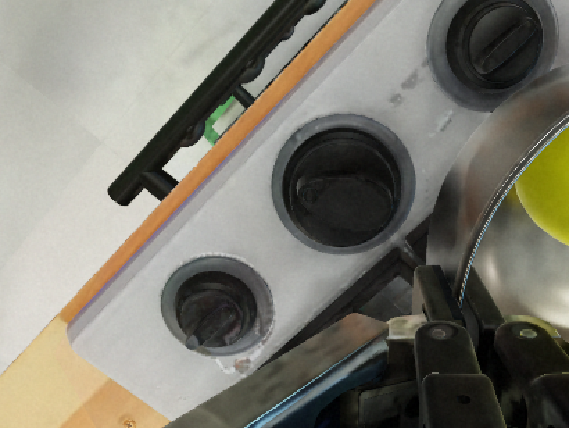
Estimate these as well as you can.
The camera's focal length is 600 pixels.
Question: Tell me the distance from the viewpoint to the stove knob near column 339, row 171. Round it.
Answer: 23cm

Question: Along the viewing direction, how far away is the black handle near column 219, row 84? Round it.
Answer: 31cm

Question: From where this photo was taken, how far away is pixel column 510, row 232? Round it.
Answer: 20cm

